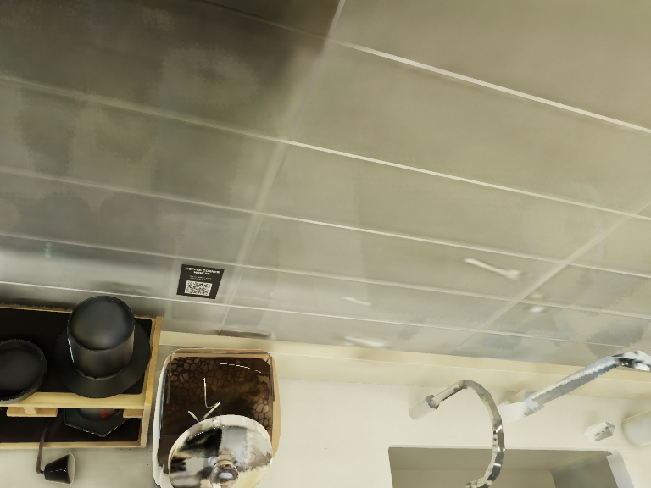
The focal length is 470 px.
The black flared cylinder located at (x=105, y=368) and the point at (x=196, y=270) are 146 millimetres apart.
The point at (x=66, y=0) and the point at (x=385, y=378) are 740 millimetres apart.
The point at (x=628, y=446) and the point at (x=2, y=329) are 1146 millimetres apart.
The point at (x=17, y=186) and the point at (x=647, y=109) are 574 millimetres apart.
The point at (x=628, y=446) appears at a camera distance of 989 millimetres.
The estimated depth of the point at (x=385, y=378) from the camera is 863 millimetres.
